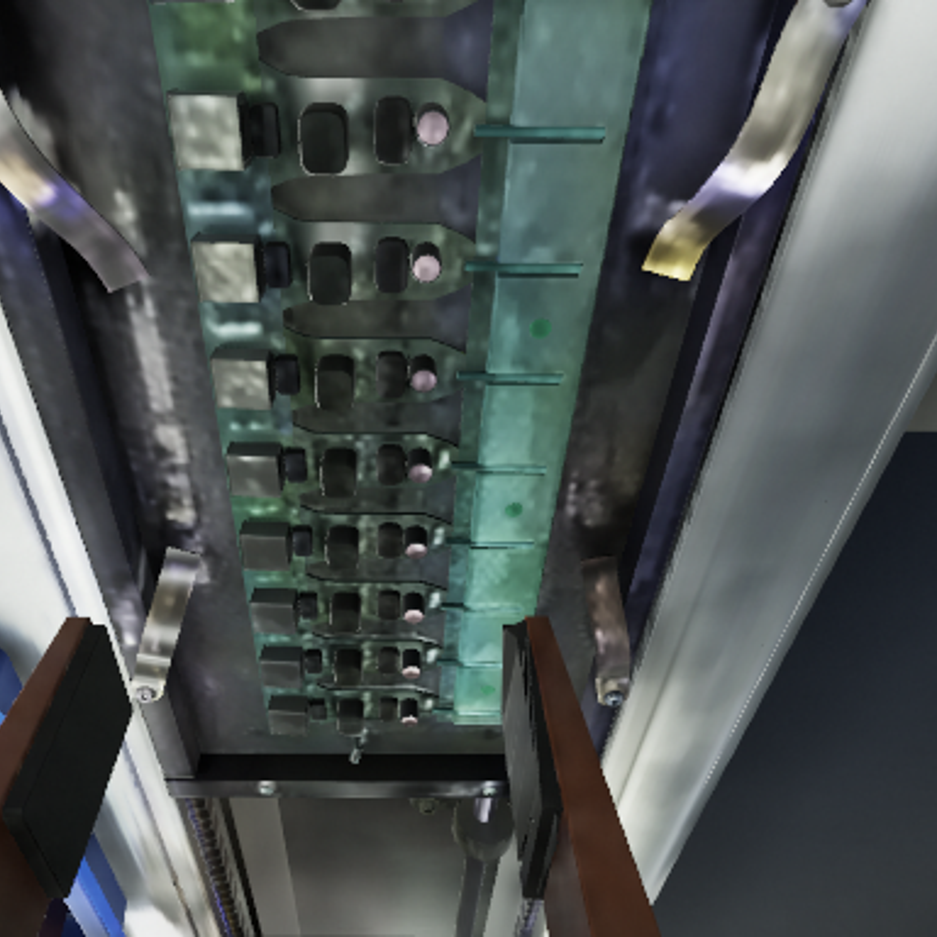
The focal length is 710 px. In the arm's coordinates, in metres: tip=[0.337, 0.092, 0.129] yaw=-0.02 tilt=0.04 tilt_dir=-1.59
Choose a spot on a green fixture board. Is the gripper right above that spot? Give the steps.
Green fixture board: at (211, 113)
Going straight down, the gripper lands at: (335, 442)
Offset right in the image ≈ -0.021 m
Offset up in the image ≈ 0.084 m
Image right, in the arm's axes = (cos(yaw), sin(yaw)) = (cos(-0.02), sin(-0.02)) = (1.000, -0.020)
Image up, in the arm's axes = (-sin(yaw), cos(yaw)) = (0.020, 1.000)
Move = offset right × image right + offset up × image up = -0.021 × (1.000, -0.020) + 0.084 × (0.020, 1.000) = (-0.019, 0.084) m
Goal = tip + move = (0.337, 0.092) + (-0.019, 0.084) = (0.318, 0.176) m
Length of the move = √((-0.019)² + 0.084²) = 0.086 m
Lined up (within 0.02 m)? 0.086 ≥ 0.02, so no
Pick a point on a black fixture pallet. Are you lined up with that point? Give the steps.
Black fixture pallet: at (696, 154)
Going straight down, the gripper lands at: (335, 442)
Offset right in the image ≈ 0.080 m
Offset up in the image ≈ 0.075 m
Image right, in the arm's axes = (cos(yaw), sin(yaw)) = (cos(-0.02), sin(-0.02)) = (1.000, -0.020)
Image up, in the arm's axes = (-sin(yaw), cos(yaw)) = (0.020, 1.000)
Move = offset right × image right + offset up × image up = 0.080 × (1.000, -0.020) + 0.075 × (0.020, 1.000) = (0.082, 0.073) m
Goal = tip + move = (0.337, 0.092) + (0.082, 0.073) = (0.419, 0.165) m
Length of the move = √(0.082² + 0.073²) = 0.110 m
Lined up (within 0.02 m)? 0.110 ≥ 0.02, so no
